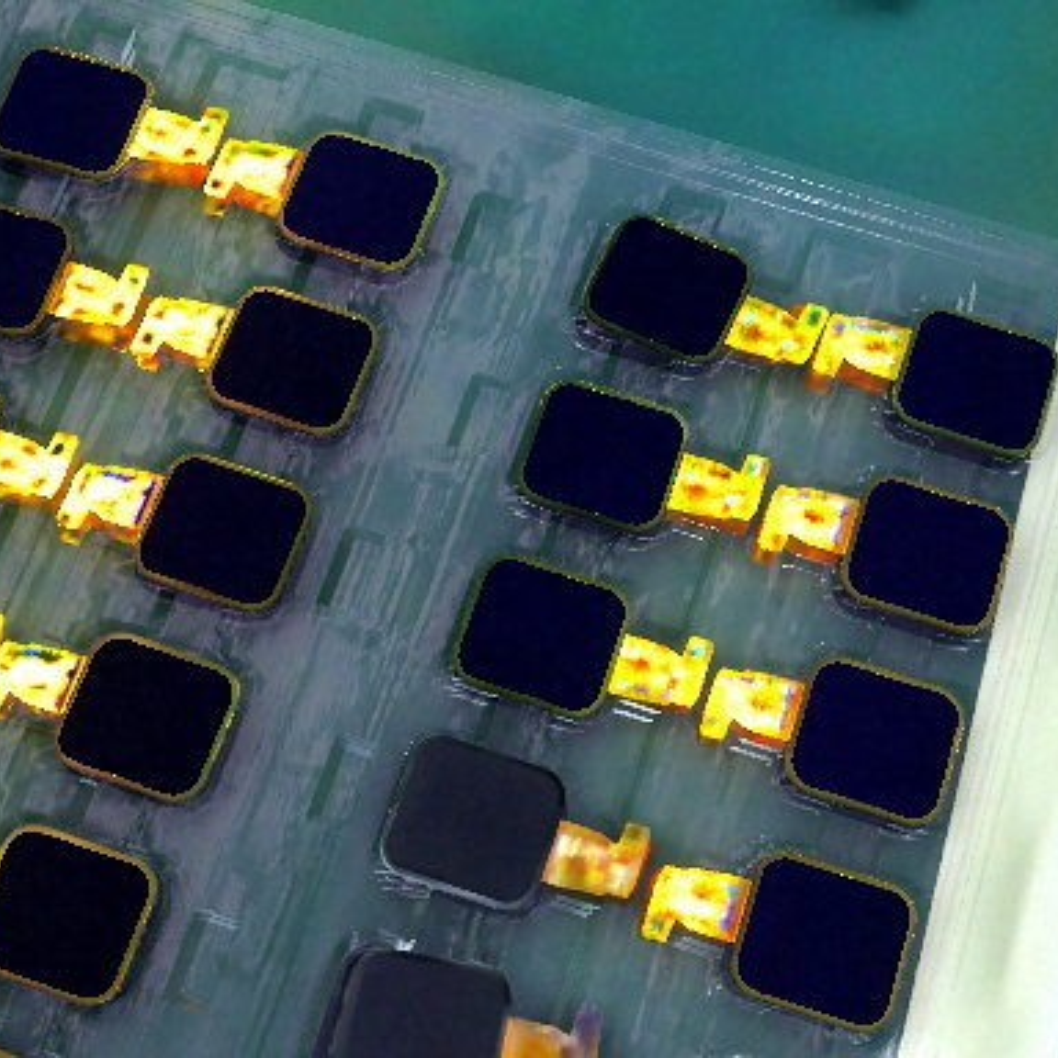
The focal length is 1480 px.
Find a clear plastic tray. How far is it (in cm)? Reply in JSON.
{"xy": [235, 874], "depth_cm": 35.5}
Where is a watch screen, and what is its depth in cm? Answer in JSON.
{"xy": [918, 541], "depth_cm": 37.8}
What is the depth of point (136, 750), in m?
0.36
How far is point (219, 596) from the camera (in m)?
0.37
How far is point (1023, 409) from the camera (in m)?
0.39
